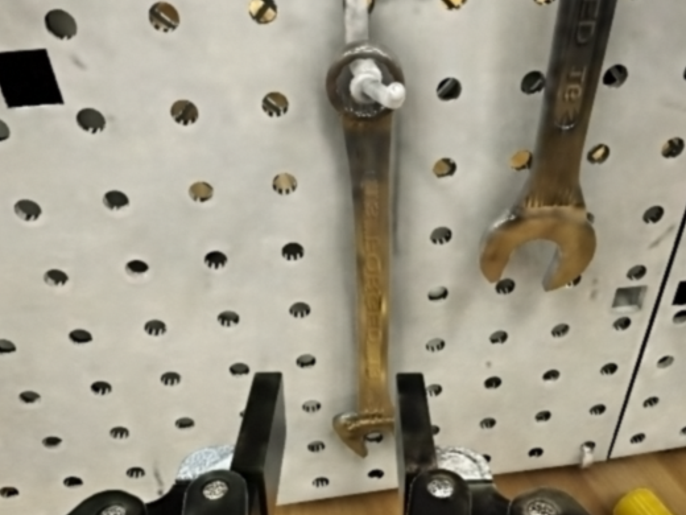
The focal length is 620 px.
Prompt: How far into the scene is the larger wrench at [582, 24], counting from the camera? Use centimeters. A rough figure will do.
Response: 15

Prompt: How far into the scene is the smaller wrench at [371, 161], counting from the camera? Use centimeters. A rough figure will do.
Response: 18

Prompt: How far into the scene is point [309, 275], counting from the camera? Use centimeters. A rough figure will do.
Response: 21

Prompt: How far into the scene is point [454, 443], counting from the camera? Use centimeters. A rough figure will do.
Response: 27

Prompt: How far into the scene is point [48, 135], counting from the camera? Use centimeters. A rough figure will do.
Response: 17

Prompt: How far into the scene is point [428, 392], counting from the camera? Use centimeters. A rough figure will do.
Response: 26

